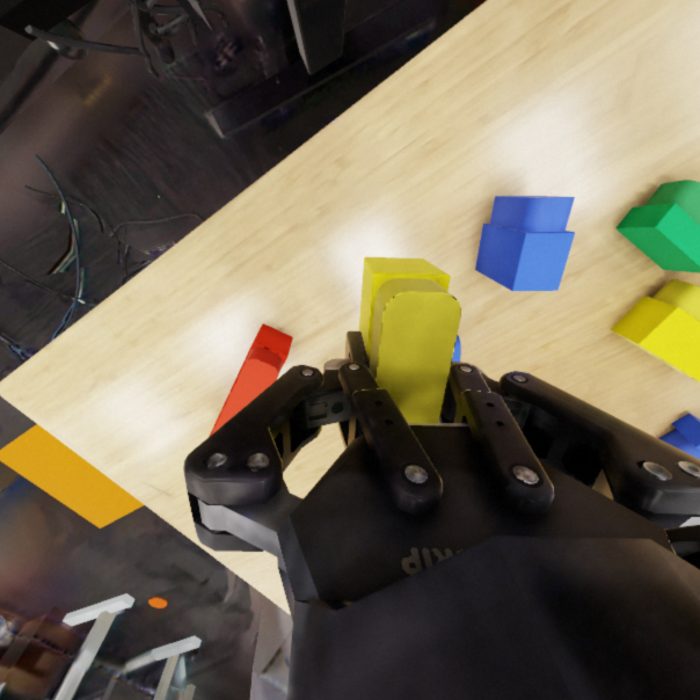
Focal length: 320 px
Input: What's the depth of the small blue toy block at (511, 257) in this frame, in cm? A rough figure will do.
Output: 22 centimeters, roughly.
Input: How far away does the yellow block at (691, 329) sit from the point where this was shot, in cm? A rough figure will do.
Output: It's about 28 centimeters away.
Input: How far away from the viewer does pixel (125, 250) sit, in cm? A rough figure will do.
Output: About 97 centimeters.
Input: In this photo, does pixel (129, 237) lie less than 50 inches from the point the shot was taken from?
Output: Yes.
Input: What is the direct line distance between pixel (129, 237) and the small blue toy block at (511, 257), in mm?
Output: Estimated: 1146 millimeters.
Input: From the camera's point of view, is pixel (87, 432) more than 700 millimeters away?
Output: No.
